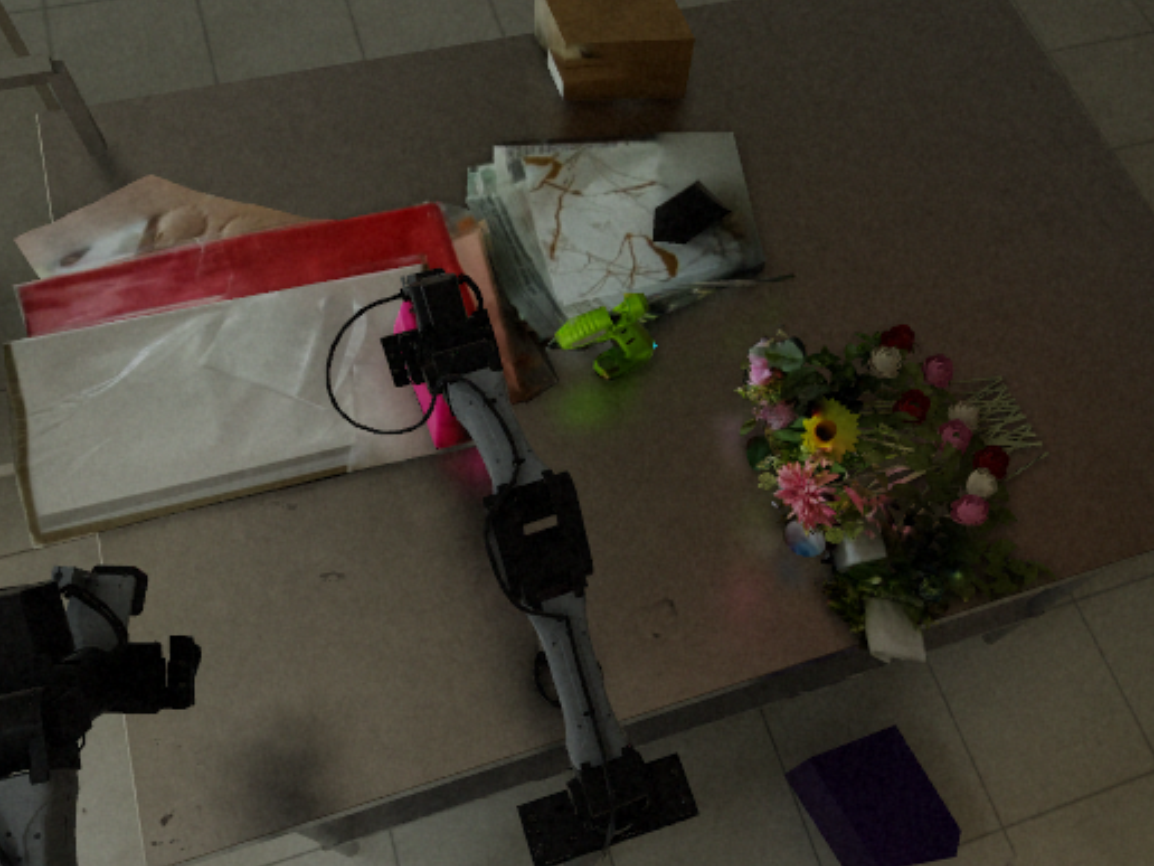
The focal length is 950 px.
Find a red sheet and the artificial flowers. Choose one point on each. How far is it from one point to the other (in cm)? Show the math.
Red sheet: at (95, 294), depth: about 136.9 cm
Artificial flowers: at (819, 419), depth: about 122.9 cm
Difference in the image plane: about 103.6 cm
Depth difference = 136.9 - 122.9 = 14.0 cm
Straight-line distance = sqrt(difference in the image plane^2 + depth difference^2) = sqrt(103.6^2 + 14.0^2) = 104.5 cm
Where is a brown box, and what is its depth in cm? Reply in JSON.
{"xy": [625, 39], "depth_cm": 152.1}
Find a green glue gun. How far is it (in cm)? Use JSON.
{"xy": [627, 327], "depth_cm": 133.6}
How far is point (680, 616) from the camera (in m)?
1.277
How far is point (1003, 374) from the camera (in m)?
1.477
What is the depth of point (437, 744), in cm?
118.4
